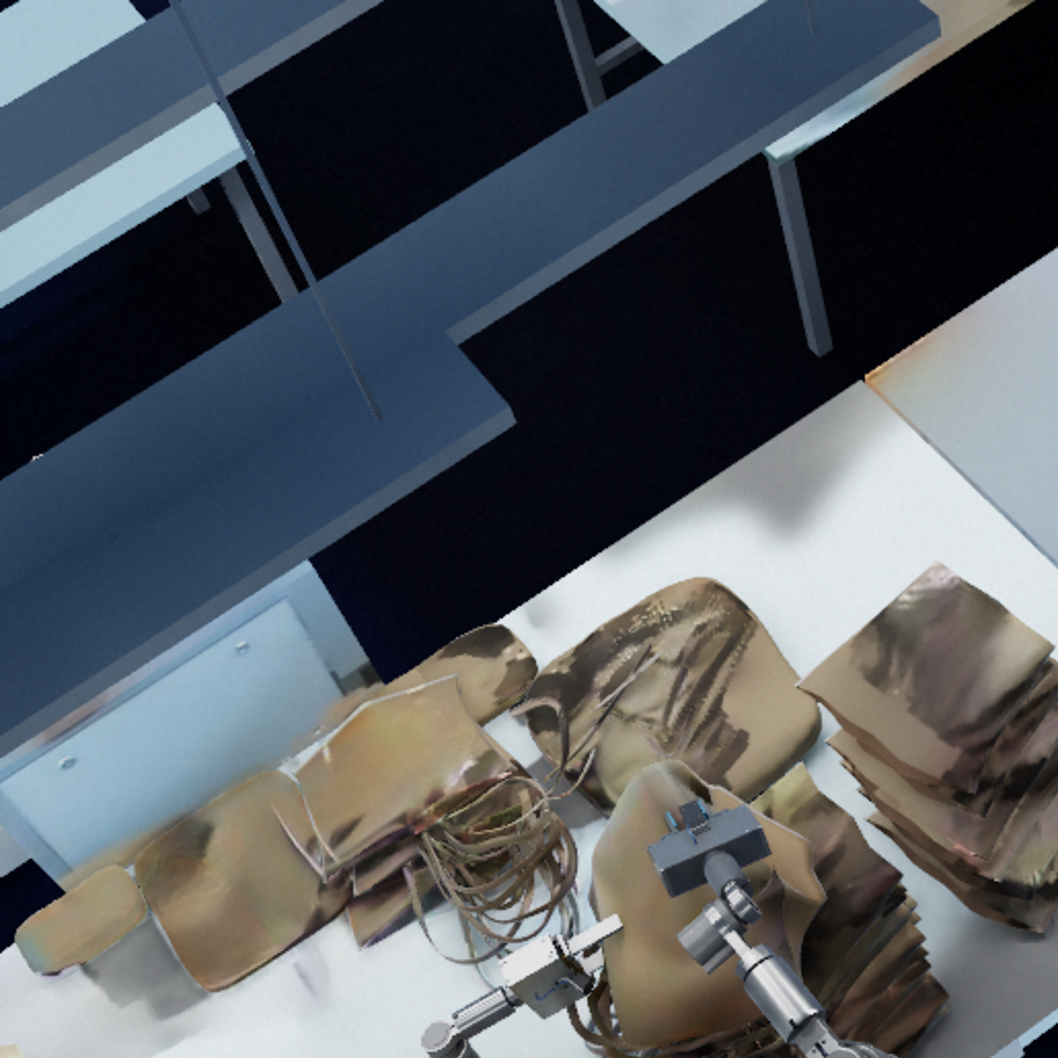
**I'd like to know the width of the flat tan bag near x=255, y=859. A rough figure will do.**
0.3 metres

**what's the real distance the flat tan bag near x=255, y=859 to the tote bag near x=409, y=767
A: 0.6 metres
B: 0.3 metres
C: 0.2 metres**
B

**The brown bag near x=898, y=958 is how far from the camera?
A: 1.5 metres
B: 3.2 metres**
B

